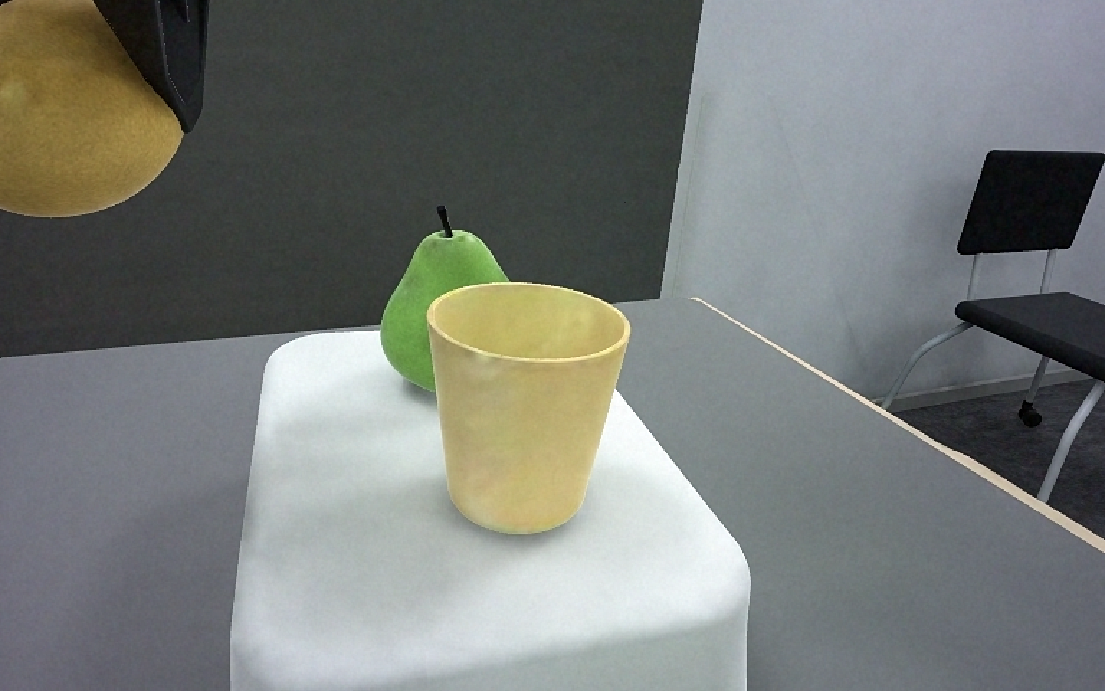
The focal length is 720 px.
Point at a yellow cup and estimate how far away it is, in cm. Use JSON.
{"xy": [510, 379], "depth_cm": 23.5}
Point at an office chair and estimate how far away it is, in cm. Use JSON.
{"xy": [1062, 336], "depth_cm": 170.9}
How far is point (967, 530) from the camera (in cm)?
46.3
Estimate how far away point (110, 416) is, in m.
0.50
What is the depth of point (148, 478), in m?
0.44
